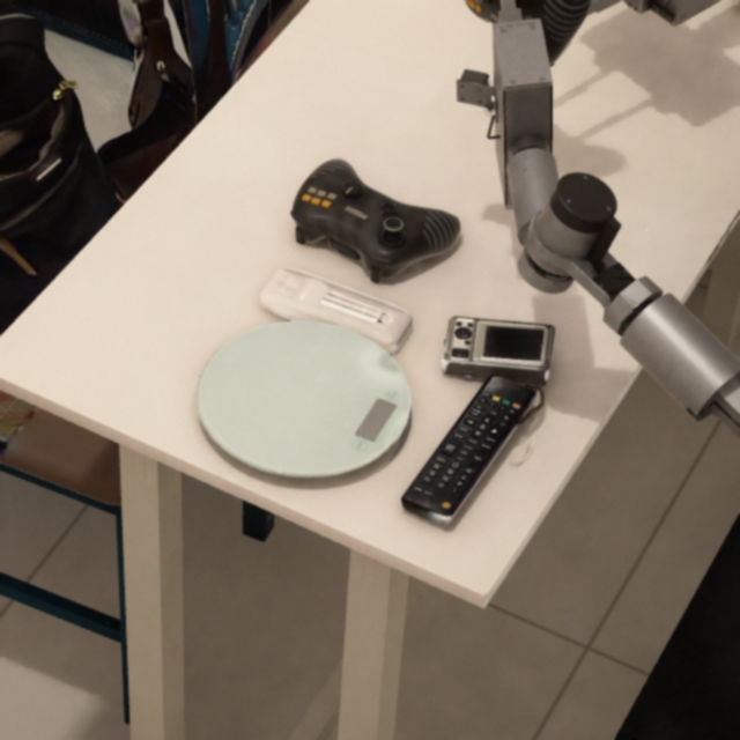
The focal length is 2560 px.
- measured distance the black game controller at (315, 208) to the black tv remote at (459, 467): 1.1 ft
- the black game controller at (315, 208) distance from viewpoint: 7.8 ft
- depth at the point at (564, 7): 7.5 ft
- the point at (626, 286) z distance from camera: 6.9 ft
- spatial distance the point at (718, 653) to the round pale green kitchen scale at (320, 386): 2.1 ft
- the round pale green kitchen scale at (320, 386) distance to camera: 7.4 ft
